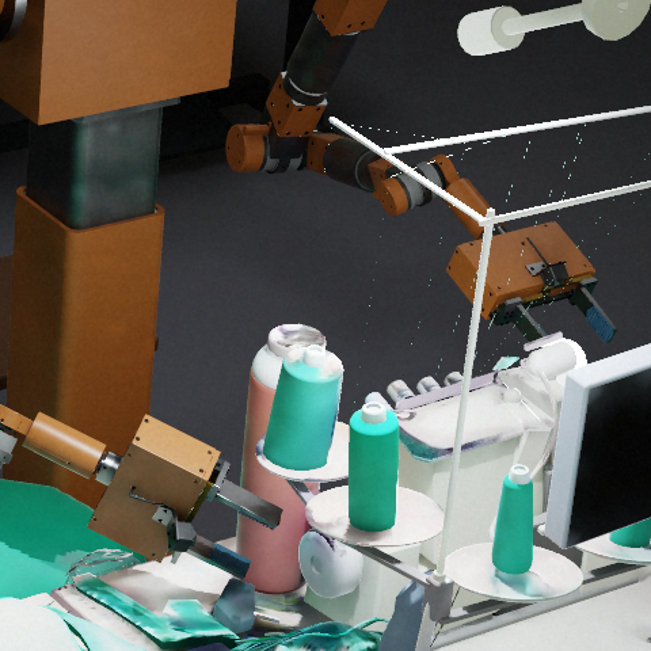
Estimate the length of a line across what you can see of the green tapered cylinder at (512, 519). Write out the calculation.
Real span ≈ 3.4 cm
Opposite edges: (496, 519), (533, 519)
Apparent span = 533 - 496 = 37 px
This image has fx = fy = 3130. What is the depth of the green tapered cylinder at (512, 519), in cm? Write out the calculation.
Distance from the camera = focal length × real span / apparent span = 3130 × 3.4 / 37 = 287.6 cm
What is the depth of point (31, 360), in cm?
388.7
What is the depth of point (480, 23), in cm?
272.7
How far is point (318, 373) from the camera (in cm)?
302.4
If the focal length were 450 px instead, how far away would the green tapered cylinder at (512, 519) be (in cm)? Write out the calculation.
Distance from the camera = focal length × real span / apparent span = 450 × 3.4 / 37 = 41.4 cm
